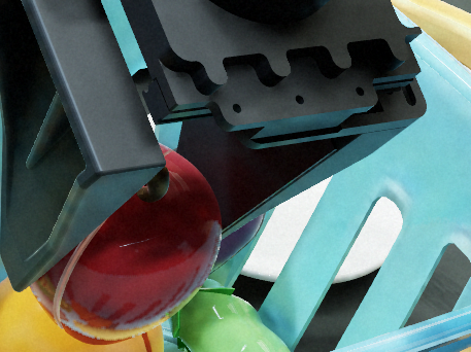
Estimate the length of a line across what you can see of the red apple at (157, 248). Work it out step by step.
Physical size ~ 5.4 cm
Endpoints: (74, 337), (213, 190)
Size in pixels = sqrt((213 - 74)**2 + (337 - 190)**2) = 202 px
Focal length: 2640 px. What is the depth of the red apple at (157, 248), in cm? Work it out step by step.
Distance from the camera = focal length * physical size / size in pixels = 2640 * 5.4 / 202 = 70.6 cm
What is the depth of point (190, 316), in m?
0.820
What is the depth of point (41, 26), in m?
0.623
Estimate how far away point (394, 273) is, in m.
0.796
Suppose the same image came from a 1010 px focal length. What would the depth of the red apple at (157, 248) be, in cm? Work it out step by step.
Distance from the camera = focal length * physical size / size in pixels = 1010 * 5.4 / 202 = 27.0 cm
